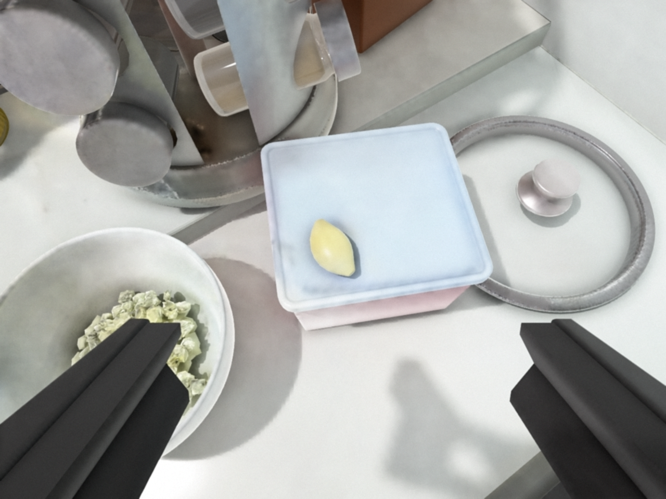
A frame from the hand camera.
TCP delta to the spice jar near (x=328, y=50) (meters; positive means left and up and forward): (0.007, 0.096, 0.162)
horizontal and vertical fingertip correction for point (x=649, y=199) (meters; count left and up as positive): (-0.221, 0.003)
point (x=299, y=281) distance (gripper tips) (meters): 0.096
point (x=620, y=281) horizontal side vs hand: right
the garlic clove near (x=336, y=261) from gripper fingertips (meters): 0.087
forward gap from fingertips along the gripper's axis to point (x=649, y=199) (meters): 0.189
TCP to point (x=620, y=281) along tool axis (meters): 0.148
